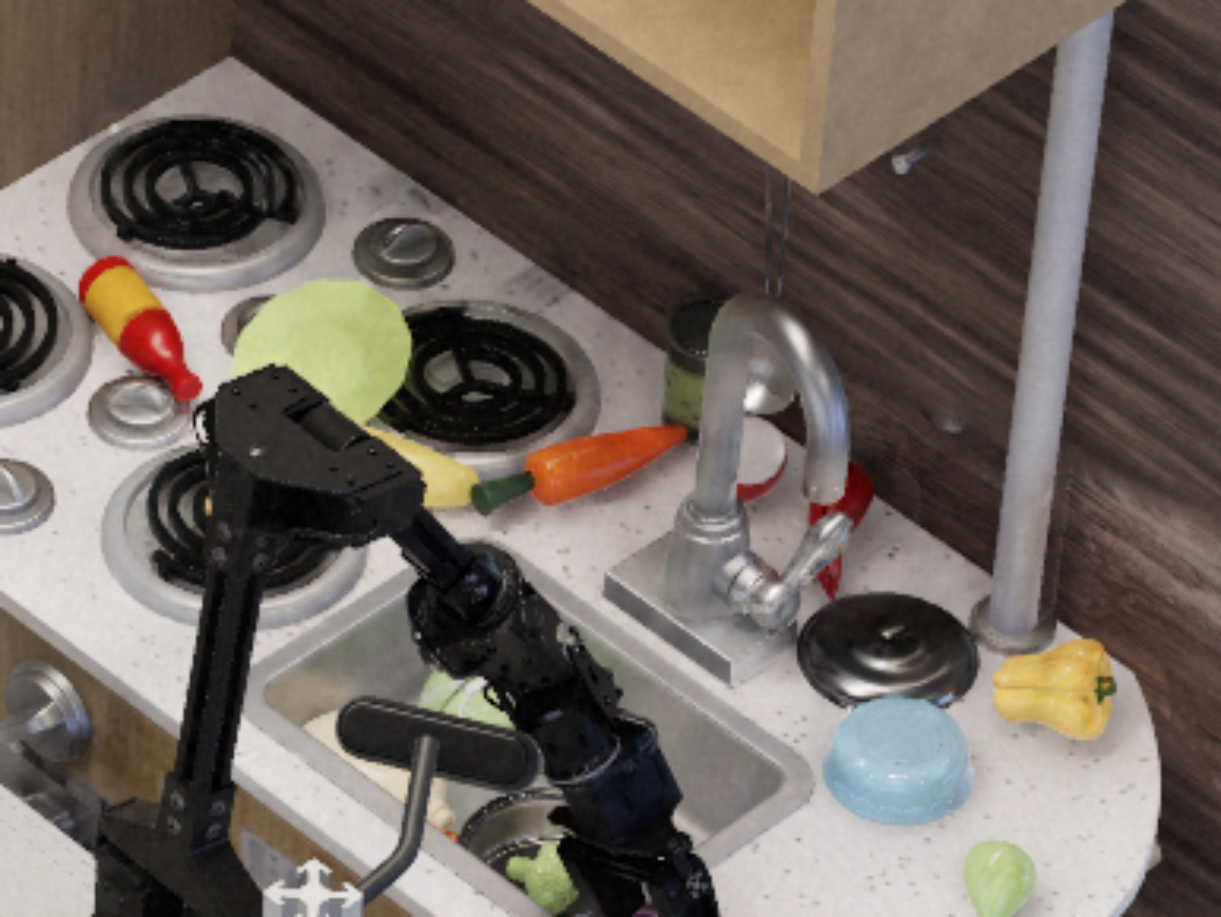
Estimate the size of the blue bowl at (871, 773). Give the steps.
Physical size: about 7.5 cm
Edge pixels: (823, 760), (970, 760)
Size in the image = 970 - 823 = 147 px
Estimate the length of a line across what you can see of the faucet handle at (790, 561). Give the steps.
Physical size: about 6.4 cm
Edge pixels: (751, 616), (825, 515)
Size in the image = sqrt((825 - 751)^2 + (616 - 515)^2) = 125 px
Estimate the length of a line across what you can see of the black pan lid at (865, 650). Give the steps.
Physical size: about 9.3 cm
Edge pixels: (797, 653), (976, 647)
Size in the image = sqrt((976 - 797)^2 + (653 - 647)^2) = 179 px
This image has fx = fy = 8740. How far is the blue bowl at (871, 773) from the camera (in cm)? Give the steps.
Distance = focal length * physical size / size in the image = 8740 * 7.5 / 147 = 445.9 cm
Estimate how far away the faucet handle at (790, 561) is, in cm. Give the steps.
Distance = focal length * physical size / size in the image = 8740 * 6.4 / 125 = 447.5 cm
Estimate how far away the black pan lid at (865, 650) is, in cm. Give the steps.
Distance = focal length * physical size / size in the image = 8740 * 9.3 / 179 = 454.1 cm
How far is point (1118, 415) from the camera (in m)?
4.422
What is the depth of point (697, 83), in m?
4.109
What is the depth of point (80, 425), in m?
4.594
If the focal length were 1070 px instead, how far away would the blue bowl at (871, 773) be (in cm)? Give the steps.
Distance = focal length * physical size / size in the image = 1070 * 7.5 / 147 = 54.6 cm
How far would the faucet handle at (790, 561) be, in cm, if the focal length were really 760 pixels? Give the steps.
Distance = focal length * physical size / size in the image = 760 * 6.4 / 125 = 38.9 cm
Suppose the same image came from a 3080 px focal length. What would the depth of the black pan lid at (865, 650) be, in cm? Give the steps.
Distance = focal length * physical size / size in the image = 3080 * 9.3 / 179 = 160.0 cm
